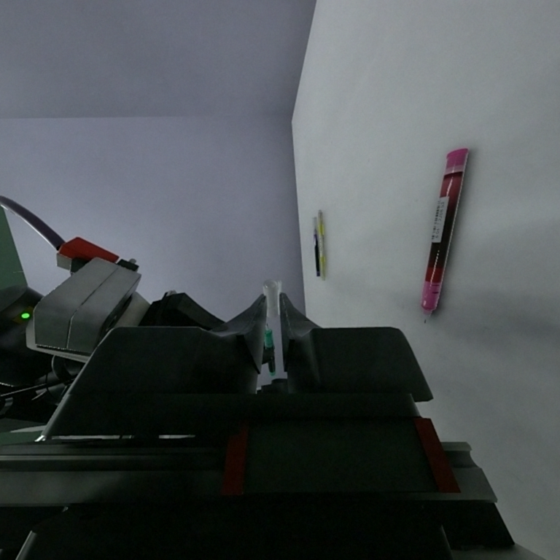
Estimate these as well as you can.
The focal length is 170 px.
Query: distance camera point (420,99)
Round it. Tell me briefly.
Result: From the viewpoint of this photo, point (420,99) is 13 cm away.
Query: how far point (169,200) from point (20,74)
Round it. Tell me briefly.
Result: Going straight from point (169,200) to point (20,74) covers 36 cm.
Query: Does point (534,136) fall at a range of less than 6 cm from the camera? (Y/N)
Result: N
